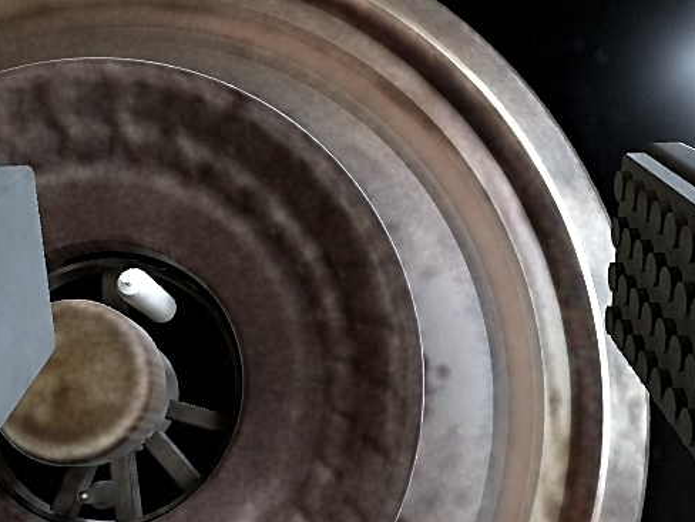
Operator: From this vantage point, how far off is the spot at column 306, row 210?
Robot: 183 mm
Operator: In this picture, how far from the camera is the spot at column 563, row 86?
Robot: 214 mm
Operator: Between the spot at column 563, row 86 and the spot at column 306, row 210, how far is it?
Robot: 69 mm
